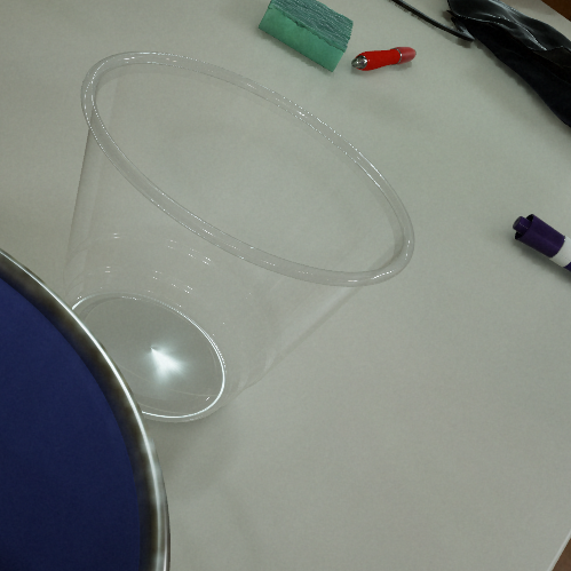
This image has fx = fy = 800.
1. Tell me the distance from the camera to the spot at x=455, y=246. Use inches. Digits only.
17.3
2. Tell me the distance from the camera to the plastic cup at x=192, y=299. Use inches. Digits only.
7.5
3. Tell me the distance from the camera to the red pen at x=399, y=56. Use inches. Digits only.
25.6
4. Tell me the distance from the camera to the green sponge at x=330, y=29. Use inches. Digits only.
22.4
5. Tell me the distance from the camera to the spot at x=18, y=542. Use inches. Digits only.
4.8
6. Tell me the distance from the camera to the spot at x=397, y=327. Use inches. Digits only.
13.4
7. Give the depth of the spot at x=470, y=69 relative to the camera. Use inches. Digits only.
31.4
